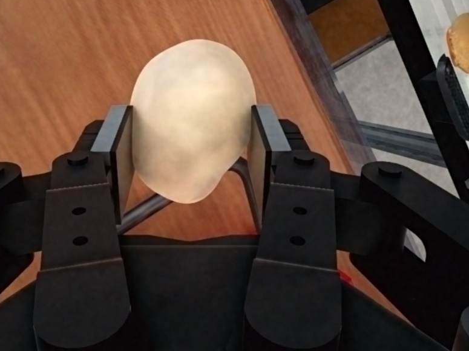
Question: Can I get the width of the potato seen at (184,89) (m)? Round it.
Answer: Close to 0.04 meters.

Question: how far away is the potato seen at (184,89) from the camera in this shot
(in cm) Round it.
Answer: Close to 15 centimeters.

